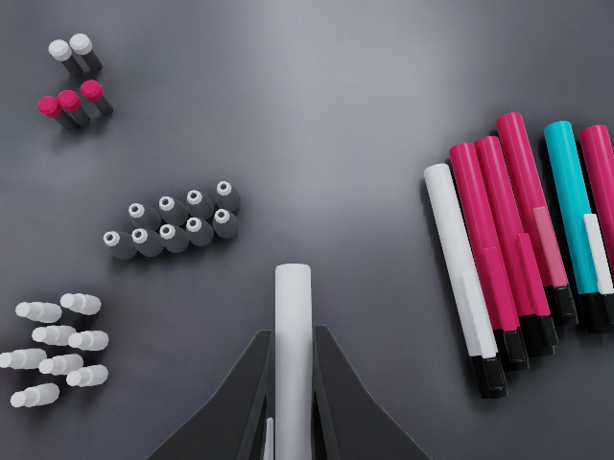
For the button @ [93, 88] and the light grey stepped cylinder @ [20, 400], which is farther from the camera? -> The button
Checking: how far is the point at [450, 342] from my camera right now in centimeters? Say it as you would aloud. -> Sixteen centimetres
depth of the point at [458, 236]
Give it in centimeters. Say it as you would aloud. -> Fifteen centimetres
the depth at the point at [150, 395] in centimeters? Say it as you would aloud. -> Fifteen centimetres
